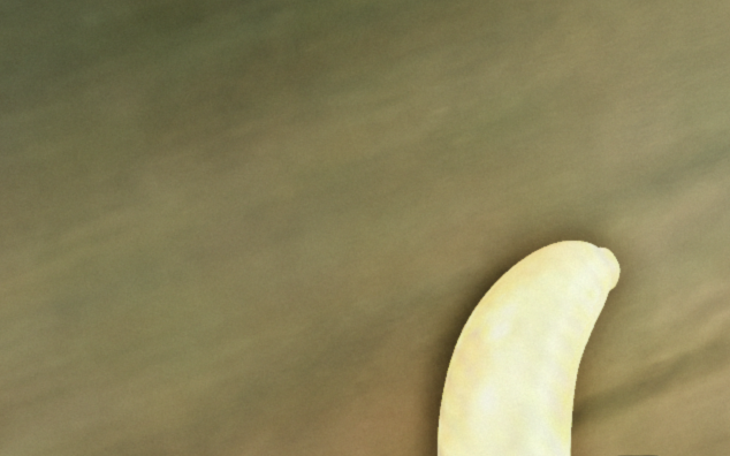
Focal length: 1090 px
The camera sees the spot at (x=365, y=185) at a depth of 20.8cm.
From the viewpoint of this photo, the spot at (x=115, y=150) is 20.9cm away.
From the spot at (x=248, y=32) to the spot at (x=556, y=223) it is 6.9cm.
The segment joining the spot at (x=625, y=344) and the spot at (x=365, y=185) has a length of 5.8cm.
Going straight from the spot at (x=115, y=150) to the spot at (x=562, y=227) covers 8.6cm.
From the viewpoint of this photo, the spot at (x=25, y=67) is 20.9cm away.
The spot at (x=556, y=223) has a depth from the camera of 20.8cm.
